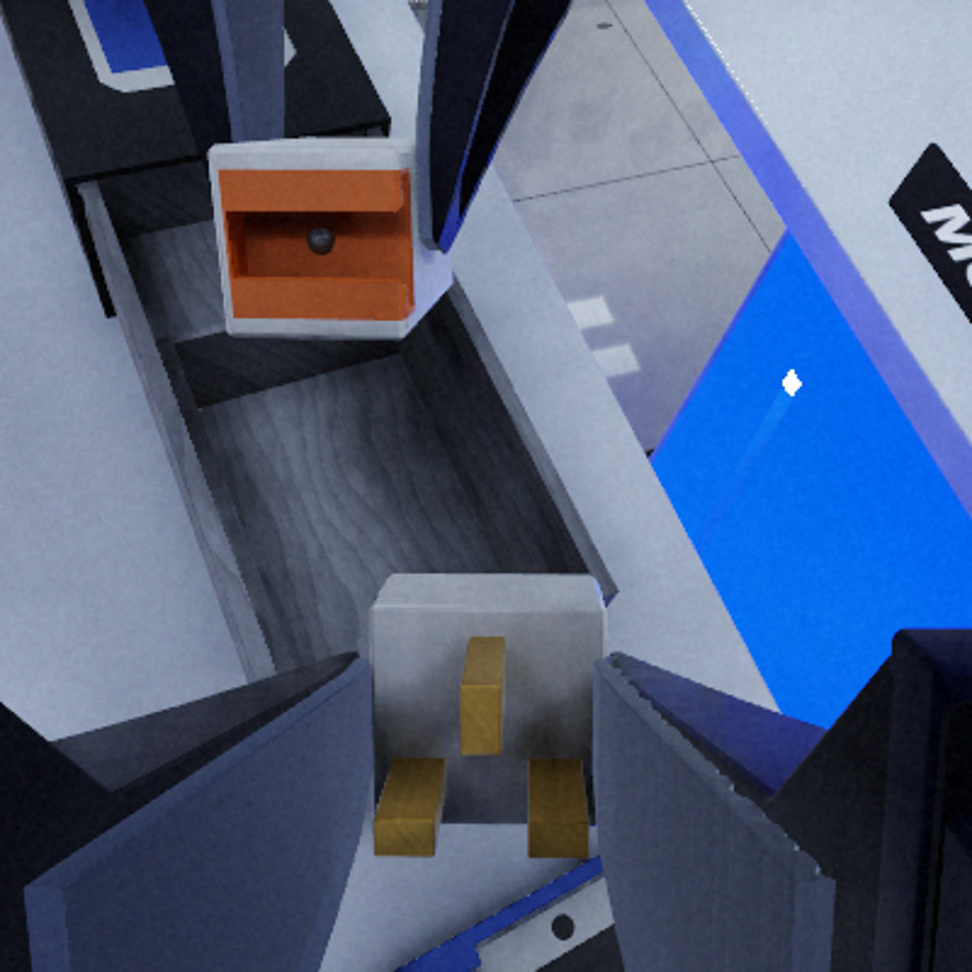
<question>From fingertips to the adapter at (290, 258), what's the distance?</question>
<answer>2.8 in.</answer>
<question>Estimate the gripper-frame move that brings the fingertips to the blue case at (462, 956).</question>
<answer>Left: 0.3 in; down: 2.8 in; forward: 2.0 in.</answer>
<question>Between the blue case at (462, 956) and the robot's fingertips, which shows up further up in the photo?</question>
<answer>The robot's fingertips.</answer>
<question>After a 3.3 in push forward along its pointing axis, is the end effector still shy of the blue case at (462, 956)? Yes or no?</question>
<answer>No.</answer>
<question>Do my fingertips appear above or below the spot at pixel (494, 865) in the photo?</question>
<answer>Above.</answer>
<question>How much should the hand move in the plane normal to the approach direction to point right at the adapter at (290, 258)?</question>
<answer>Left: 1.2 in; up: 2.1 in.</answer>
